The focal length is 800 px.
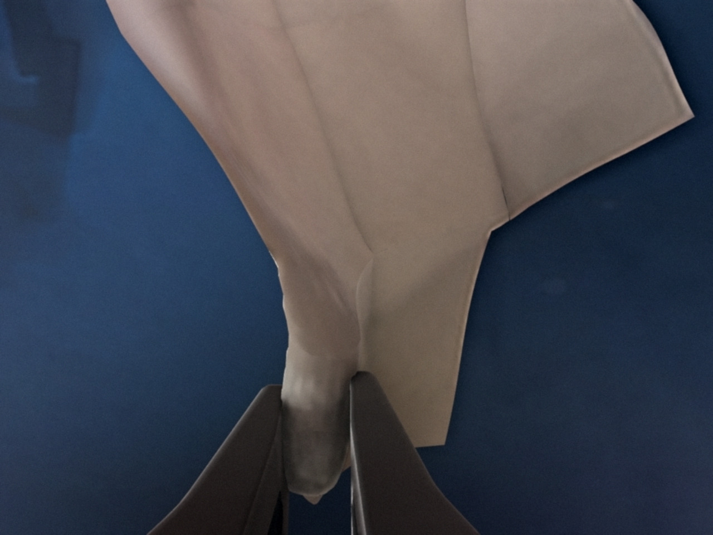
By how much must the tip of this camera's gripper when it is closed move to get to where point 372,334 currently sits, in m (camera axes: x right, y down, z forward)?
(0.009, -0.008, 0.039)

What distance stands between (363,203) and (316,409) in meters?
0.059

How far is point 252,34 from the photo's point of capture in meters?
0.137

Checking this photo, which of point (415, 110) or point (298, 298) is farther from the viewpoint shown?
point (415, 110)

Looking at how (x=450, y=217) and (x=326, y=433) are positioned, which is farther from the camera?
(x=450, y=217)

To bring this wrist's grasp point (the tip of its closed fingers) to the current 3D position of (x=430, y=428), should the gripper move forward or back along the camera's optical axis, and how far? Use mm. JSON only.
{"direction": "forward", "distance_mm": 50}

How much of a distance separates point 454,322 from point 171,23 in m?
0.084

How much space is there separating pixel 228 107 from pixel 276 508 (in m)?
0.059

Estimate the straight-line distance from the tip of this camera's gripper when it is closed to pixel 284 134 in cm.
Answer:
4.7

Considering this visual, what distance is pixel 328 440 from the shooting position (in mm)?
107

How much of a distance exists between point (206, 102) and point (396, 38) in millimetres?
56

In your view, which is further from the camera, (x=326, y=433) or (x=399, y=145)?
(x=399, y=145)

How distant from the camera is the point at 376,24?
159 millimetres

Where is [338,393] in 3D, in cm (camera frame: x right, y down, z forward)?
(-0.2, 1.7, 10.6)

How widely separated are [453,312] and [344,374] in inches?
2.58

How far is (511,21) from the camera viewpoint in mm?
164

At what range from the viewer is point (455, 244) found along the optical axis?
167mm

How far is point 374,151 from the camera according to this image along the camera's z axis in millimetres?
158

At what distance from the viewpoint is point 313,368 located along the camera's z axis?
0.105 meters

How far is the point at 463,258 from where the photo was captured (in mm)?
169

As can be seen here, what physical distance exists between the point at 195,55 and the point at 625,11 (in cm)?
8.8

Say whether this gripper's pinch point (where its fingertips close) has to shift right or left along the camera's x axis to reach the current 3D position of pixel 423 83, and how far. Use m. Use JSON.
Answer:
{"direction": "right", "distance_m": 0.019}

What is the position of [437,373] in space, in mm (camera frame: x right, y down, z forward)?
(17, 22, 167)

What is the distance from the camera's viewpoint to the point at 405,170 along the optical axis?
0.162 m

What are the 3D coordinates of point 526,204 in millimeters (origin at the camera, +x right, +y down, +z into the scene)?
(37, -13, 173)
